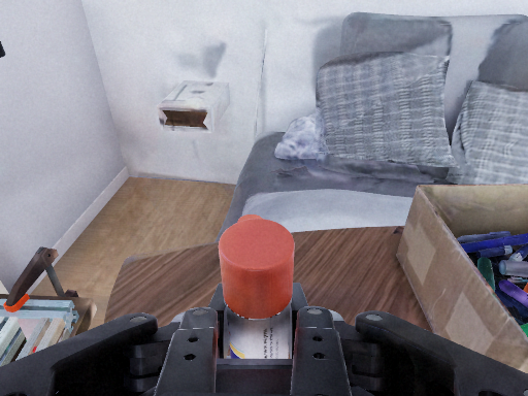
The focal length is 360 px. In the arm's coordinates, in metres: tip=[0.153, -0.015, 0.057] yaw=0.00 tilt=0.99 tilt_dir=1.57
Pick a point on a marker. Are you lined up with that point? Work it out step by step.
Marker: pixel (515, 270)
Going straight down, the gripper lands at: (260, 387)
Gap right in the picture: about 0.260 m
Gap up in the picture: about 0.148 m
Picture right, in the arm's axes = (cos(yaw), sin(yaw)) = (cos(0.00), sin(0.00)) = (1.000, 0.000)
Picture up, in the arm's axes = (-sin(yaw), cos(yaw)) = (0.000, 1.000)
Move = gap right * picture right + gap up * picture up = 0.260 * (1.000, 0.000) + 0.148 * (0.000, 1.000) = (0.260, 0.148) m
New position = tip + move = (0.153, -0.015) + (0.260, 0.148) = (0.413, 0.133) m
Distance to move = sqrt(0.260^2 + 0.148^2) = 0.299 m
Lined up (within 0.02 m)? 0.299 >= 0.02, so no
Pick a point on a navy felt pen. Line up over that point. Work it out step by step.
Navy felt pen: pixel (498, 252)
Going straight down, the gripper lands at: (260, 387)
Gap right in the picture: about 0.261 m
Gap up in the picture: about 0.179 m
Picture right, in the arm's axes = (cos(yaw), sin(yaw)) = (cos(0.00), sin(0.00)) = (1.000, 0.000)
Picture up, in the arm's axes = (-sin(yaw), cos(yaw)) = (0.000, 1.000)
Move = gap right * picture right + gap up * picture up = 0.261 * (1.000, 0.000) + 0.179 * (0.000, 1.000) = (0.261, 0.179) m
New position = tip + move = (0.153, -0.015) + (0.261, 0.179) = (0.414, 0.164) m
Distance to move = sqrt(0.261^2 + 0.179^2) = 0.316 m
Lined up before the move (within 0.02 m)? 0.316 >= 0.02, so no
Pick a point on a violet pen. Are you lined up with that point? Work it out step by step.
Violet pen: pixel (520, 297)
Going straight down, the gripper lands at: (260, 387)
Gap right in the picture: about 0.249 m
Gap up in the picture: about 0.117 m
Picture right, in the arm's axes = (cos(yaw), sin(yaw)) = (cos(0.00), sin(0.00)) = (1.000, 0.000)
Picture up, in the arm's axes = (-sin(yaw), cos(yaw)) = (0.000, 1.000)
Move = gap right * picture right + gap up * picture up = 0.249 * (1.000, 0.000) + 0.117 * (0.000, 1.000) = (0.249, 0.117) m
New position = tip + move = (0.153, -0.015) + (0.249, 0.117) = (0.402, 0.102) m
Distance to move = sqrt(0.249^2 + 0.117^2) = 0.275 m
Lined up (within 0.02 m)? 0.275 >= 0.02, so no
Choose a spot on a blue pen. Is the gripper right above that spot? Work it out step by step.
Blue pen: pixel (477, 246)
Going straight down, the gripper lands at: (260, 387)
Gap right in the picture: about 0.241 m
Gap up in the picture: about 0.186 m
Picture right, in the arm's axes = (cos(yaw), sin(yaw)) = (cos(0.00), sin(0.00)) = (1.000, 0.000)
Picture up, in the arm's axes = (-sin(yaw), cos(yaw)) = (0.000, 1.000)
Move = gap right * picture right + gap up * picture up = 0.241 * (1.000, 0.000) + 0.186 * (0.000, 1.000) = (0.241, 0.186) m
New position = tip + move = (0.153, -0.015) + (0.241, 0.186) = (0.394, 0.171) m
Distance to move = sqrt(0.241^2 + 0.186^2) = 0.304 m
Lined up (within 0.02 m)? 0.304 >= 0.02, so no
